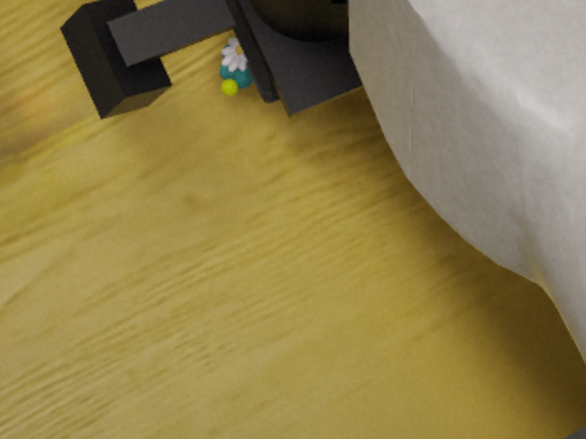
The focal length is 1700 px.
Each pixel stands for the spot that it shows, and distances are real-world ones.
How far are pixel (555, 90) and pixel (571, 129) from each other?
Answer:
1.2 centimetres
between pixel (321, 72) and pixel (419, 122) which is further from camera
Answer:
pixel (321, 72)
what depth is pixel (571, 129) at
Answer:
47.3 centimetres
